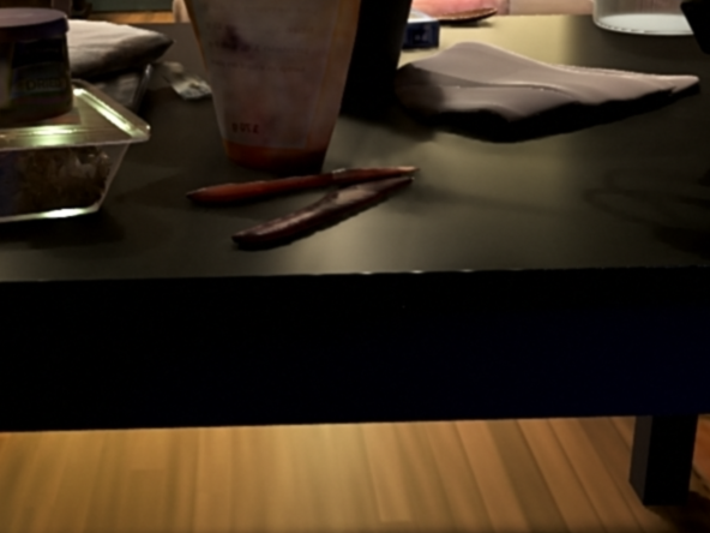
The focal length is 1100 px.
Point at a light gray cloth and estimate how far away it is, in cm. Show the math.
Position in the image: (435, 89)
Endpoints: (394, 77), (683, 90)
Size in the image = √((683 − 394)² + (90 − 77)²) = 289 px
Actual size ≈ 27.5 cm
Depth = focal length × actual size / size in the image = 1100 × 27.5 / 289 = 104.7 cm
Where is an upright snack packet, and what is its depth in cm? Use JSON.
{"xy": [305, 17], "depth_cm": 80.3}
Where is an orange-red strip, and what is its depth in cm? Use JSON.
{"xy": [236, 193], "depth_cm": 76.7}
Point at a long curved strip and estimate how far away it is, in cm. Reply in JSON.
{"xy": [324, 209], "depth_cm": 73.0}
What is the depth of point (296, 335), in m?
0.675
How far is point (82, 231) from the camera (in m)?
0.719
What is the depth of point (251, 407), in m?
0.691
